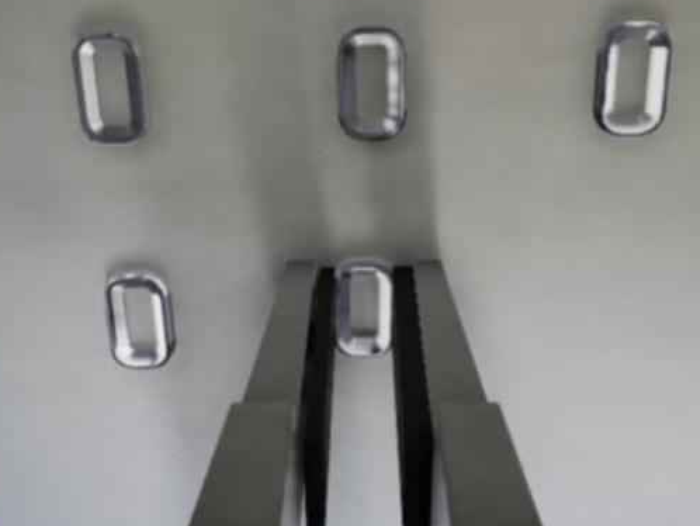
<question>Find out if pixel (x=364, y=123) is farther than 0.32 meters from the camera</question>
<answer>Nope</answer>
<question>Can you tell how much farther the camera is from pixel (x=322, y=485) than from pixel (x=214, y=511)? Reply in plain English.</question>
<answer>From the viewpoint, pixel (x=322, y=485) is farther than pixel (x=214, y=511) by approximately 0.020 meters.</answer>
<question>What's the camera depth reading for pixel (x=271, y=369)? Reply in plain English.</question>
<answer>Pixel (x=271, y=369) lies at roughly 0.113 meters from the camera.</answer>
<question>What's the camera depth reading for pixel (x=370, y=130)? Reply in plain English.</question>
<answer>The camera is separated from pixel (x=370, y=130) by 0.132 meters.</answer>
<question>What distance is there between pixel (x=322, y=485) and pixel (x=440, y=440)? Reply in plain English.</question>
<answer>A string stretched from pixel (x=322, y=485) to pixel (x=440, y=440) would measure 0.017 meters.</answer>
<question>Distance of pixel (x=440, y=440) from the lens? Reply in plain English.</question>
<answer>The depth of pixel (x=440, y=440) is 0.093 meters.</answer>
